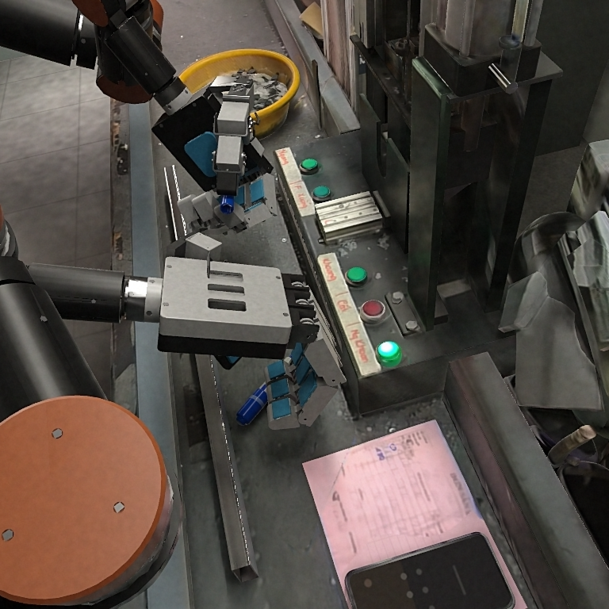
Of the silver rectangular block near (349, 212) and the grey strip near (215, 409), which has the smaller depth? Closer: the grey strip
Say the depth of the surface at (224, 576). Its depth is about 586 mm.
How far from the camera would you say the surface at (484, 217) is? It's 590 mm away.
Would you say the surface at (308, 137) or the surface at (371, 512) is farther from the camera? My answer is the surface at (308, 137).
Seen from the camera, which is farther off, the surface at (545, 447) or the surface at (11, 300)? The surface at (545, 447), by depth.
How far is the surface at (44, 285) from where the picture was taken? Approximately 474 mm.
